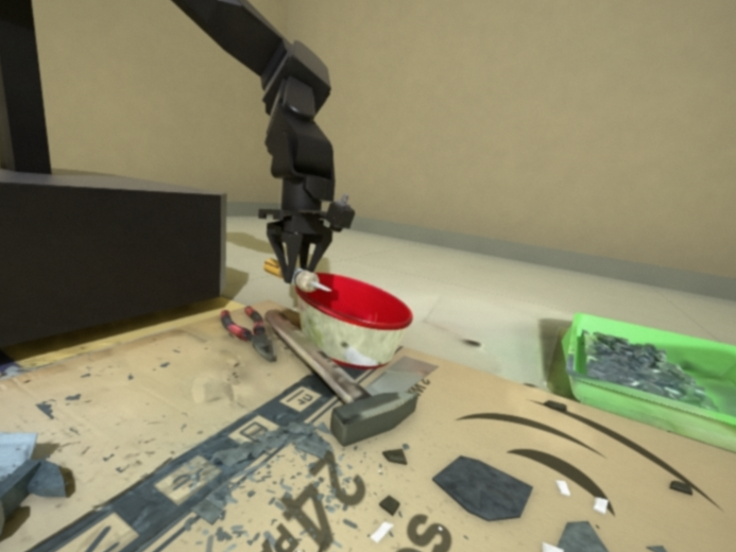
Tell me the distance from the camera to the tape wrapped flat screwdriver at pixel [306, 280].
~18.6 inches.

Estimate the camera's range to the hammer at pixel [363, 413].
~15.1 inches.

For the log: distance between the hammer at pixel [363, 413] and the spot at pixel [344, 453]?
~1.8 inches.

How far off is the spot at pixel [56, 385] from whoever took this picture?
~16.4 inches.

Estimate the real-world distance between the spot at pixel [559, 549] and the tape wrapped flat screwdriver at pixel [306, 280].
~15.0 inches.

